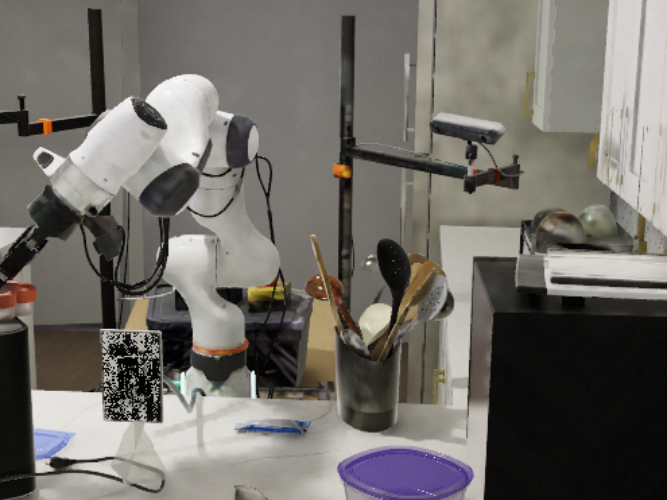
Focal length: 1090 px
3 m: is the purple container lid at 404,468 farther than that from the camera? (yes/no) no
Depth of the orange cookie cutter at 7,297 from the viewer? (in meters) 1.58 m
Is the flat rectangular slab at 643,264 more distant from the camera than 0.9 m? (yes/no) yes
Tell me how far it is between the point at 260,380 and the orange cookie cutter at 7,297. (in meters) 1.05 m
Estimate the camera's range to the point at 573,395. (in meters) 1.40 m
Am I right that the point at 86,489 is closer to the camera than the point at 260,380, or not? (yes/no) yes
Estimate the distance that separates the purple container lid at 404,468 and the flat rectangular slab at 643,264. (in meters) 0.45 m
